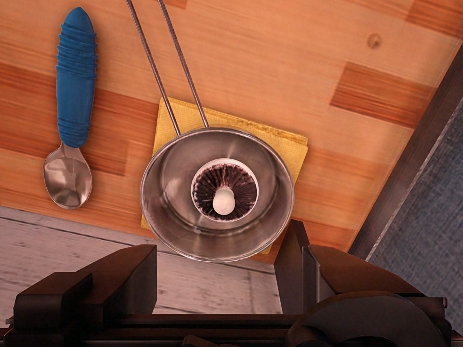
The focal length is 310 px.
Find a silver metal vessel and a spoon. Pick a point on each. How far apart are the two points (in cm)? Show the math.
Silver metal vessel: at (228, 240), depth ≈ 23.8 cm
Spoon: at (74, 178), depth ≈ 23.1 cm
Gap across the image ≈ 12.5 cm
Depth gap = 23.8 - 23.1 = 0.7 cm
Distance = sqrt(gap across the image^2 + depth gap^2) = sqrt(12.5^2 + 0.7^2) = 12.5 cm
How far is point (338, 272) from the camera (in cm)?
7.8
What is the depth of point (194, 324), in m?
0.072
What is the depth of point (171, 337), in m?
0.064
